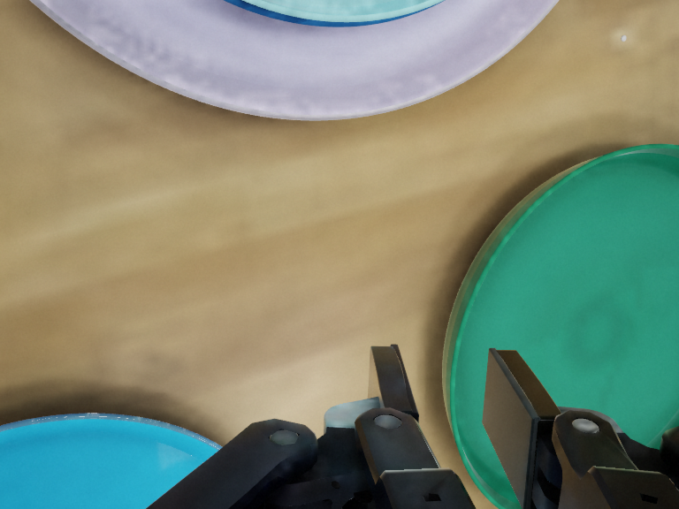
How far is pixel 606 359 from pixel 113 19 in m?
0.264

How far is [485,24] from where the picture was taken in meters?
0.245

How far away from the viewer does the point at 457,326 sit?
0.264 m

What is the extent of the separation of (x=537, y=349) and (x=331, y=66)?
16.2 centimetres

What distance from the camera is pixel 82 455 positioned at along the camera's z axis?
9.21 inches

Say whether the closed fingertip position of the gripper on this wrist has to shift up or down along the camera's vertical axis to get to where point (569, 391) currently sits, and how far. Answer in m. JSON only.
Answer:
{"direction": "down", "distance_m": 0.034}

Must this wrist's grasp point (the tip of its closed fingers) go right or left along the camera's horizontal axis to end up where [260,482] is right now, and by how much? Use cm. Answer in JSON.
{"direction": "left", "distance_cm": 3.7}

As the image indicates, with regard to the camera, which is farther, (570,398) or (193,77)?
(570,398)

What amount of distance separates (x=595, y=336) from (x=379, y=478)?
0.810ft

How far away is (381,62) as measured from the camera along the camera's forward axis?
0.782 ft

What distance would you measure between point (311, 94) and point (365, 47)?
0.029 m

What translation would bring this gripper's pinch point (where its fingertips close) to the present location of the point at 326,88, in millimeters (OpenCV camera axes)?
(-30, -91, 61)

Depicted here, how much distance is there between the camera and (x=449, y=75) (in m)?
0.236

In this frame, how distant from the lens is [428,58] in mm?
241

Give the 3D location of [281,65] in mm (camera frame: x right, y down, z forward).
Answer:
(-20, -65, 226)

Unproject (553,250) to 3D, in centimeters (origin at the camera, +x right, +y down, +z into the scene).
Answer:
(9.6, -0.2, 29.3)

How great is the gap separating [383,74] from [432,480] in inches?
6.77

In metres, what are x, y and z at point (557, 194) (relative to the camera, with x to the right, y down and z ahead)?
(0.095, -0.026, 0.286)

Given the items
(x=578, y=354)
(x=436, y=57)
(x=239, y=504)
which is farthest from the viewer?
(x=578, y=354)

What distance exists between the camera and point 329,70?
0.232 m

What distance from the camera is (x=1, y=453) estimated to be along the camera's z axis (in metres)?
0.223

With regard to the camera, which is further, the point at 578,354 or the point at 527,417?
the point at 578,354

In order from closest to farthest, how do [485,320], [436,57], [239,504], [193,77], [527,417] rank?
[239,504], [527,417], [193,77], [436,57], [485,320]

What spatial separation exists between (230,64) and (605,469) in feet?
0.562

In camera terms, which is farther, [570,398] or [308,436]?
[570,398]

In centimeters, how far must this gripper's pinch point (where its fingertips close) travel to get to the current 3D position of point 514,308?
13.6

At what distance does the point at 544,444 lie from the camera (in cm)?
12.7
